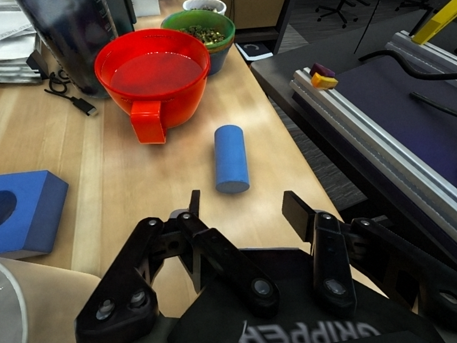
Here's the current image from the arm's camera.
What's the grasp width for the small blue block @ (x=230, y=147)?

The real-world width of the small blue block @ (x=230, y=147) is close to 0.036 meters.

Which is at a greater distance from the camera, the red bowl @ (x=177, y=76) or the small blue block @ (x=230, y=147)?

Between the red bowl @ (x=177, y=76) and the small blue block @ (x=230, y=147), the object deeper in the scene is the red bowl.

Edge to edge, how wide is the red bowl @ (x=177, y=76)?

To fit around the red bowl @ (x=177, y=76), the fingers should spread 0.137 meters.

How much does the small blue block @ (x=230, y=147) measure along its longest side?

Measured end to end, the small blue block @ (x=230, y=147) is approximately 0.083 meters.

